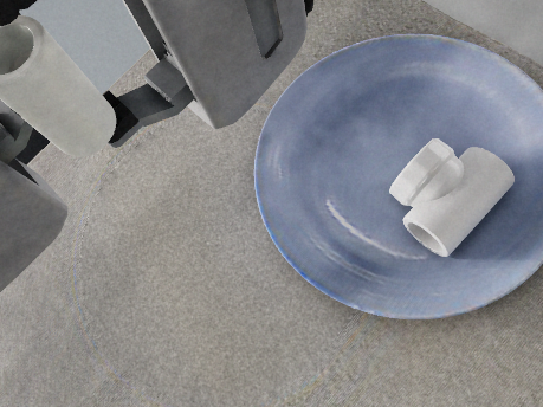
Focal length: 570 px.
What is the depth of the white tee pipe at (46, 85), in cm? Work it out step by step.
Actual size ~ 2.8 cm
Opposite edges: (17, 114), (72, 60)
Size in pixels = sqrt((72 - 17)**2 + (114 - 60)**2) = 77 px
Distance from the camera = focal length * actual size / size in pixels = 570 * 2.8 / 77 = 20.7 cm
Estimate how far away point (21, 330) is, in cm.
42.1
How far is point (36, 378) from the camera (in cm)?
40.5
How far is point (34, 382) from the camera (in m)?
0.404
